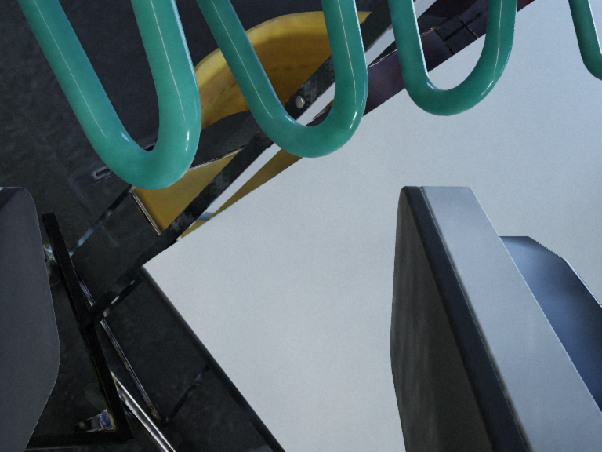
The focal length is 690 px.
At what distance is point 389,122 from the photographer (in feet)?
3.930

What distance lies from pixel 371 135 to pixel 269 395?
48.8cm

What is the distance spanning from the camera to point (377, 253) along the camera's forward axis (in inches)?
42.04

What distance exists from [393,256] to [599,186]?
2.061ft

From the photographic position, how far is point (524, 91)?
144.9 cm

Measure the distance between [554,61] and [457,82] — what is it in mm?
357

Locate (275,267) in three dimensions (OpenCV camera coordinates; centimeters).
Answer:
(-3.5, 5.7, 96.2)

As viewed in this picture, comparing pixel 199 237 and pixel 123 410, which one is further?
pixel 123 410

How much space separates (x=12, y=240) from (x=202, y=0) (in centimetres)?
15.9

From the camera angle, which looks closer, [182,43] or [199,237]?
[182,43]

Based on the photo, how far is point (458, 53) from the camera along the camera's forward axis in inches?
54.28

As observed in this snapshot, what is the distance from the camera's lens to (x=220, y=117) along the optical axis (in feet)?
4.302

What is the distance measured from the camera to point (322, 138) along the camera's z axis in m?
0.184

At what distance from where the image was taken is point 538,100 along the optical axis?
146.3cm

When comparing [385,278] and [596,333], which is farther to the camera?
[385,278]

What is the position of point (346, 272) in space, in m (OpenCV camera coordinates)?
(0.068, 0.069, 1.023)

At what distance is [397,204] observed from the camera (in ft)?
3.709

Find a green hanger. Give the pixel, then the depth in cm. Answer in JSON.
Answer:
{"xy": [257, 93], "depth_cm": 20.0}
